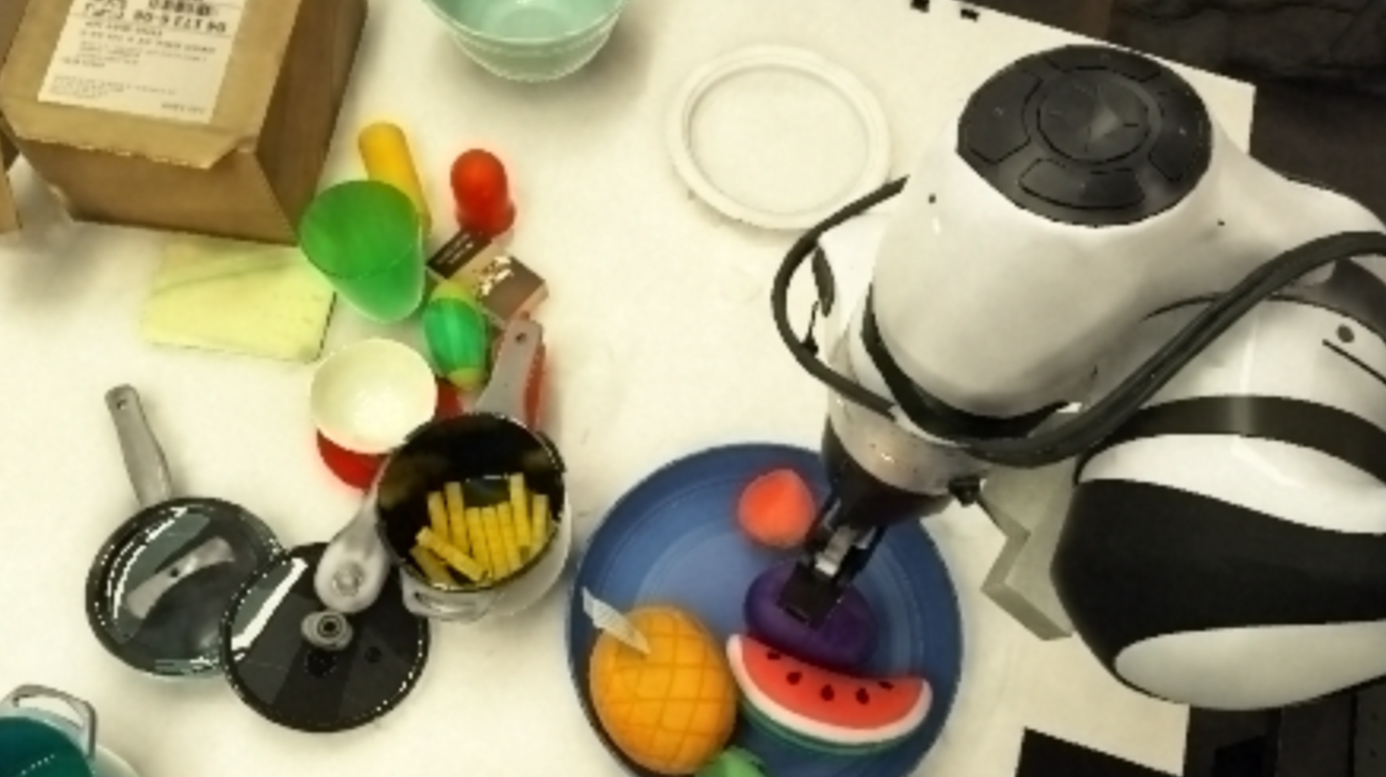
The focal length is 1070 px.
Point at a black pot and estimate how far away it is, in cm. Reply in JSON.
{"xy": [429, 461], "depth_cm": 68.8}
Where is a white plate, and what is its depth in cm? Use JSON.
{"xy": [740, 156], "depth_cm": 84.4}
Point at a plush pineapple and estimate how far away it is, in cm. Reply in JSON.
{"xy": [661, 670], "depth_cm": 60.4}
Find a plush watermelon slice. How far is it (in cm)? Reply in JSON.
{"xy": [769, 699], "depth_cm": 63.2}
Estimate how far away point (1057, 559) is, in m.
0.343
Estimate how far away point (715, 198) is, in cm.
80.4
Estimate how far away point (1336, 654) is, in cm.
30.0
